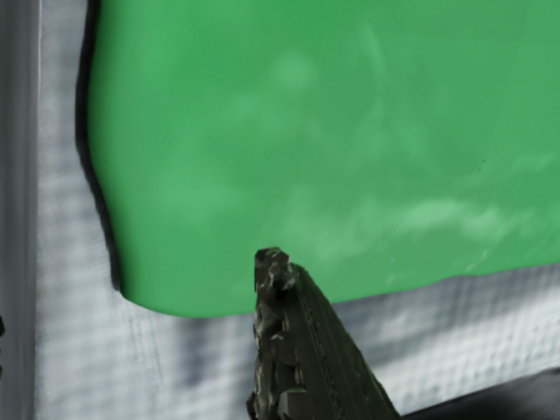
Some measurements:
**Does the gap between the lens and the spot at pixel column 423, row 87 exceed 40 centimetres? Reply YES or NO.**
NO

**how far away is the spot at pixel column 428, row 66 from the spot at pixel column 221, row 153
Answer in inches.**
Around 2.1 inches

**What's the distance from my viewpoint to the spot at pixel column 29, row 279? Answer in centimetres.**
Around 17.3 centimetres

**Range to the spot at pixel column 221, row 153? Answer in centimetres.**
Around 17.8 centimetres

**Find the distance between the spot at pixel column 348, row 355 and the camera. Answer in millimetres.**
Around 72 millimetres

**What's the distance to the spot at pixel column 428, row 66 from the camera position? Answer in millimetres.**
Around 201 millimetres

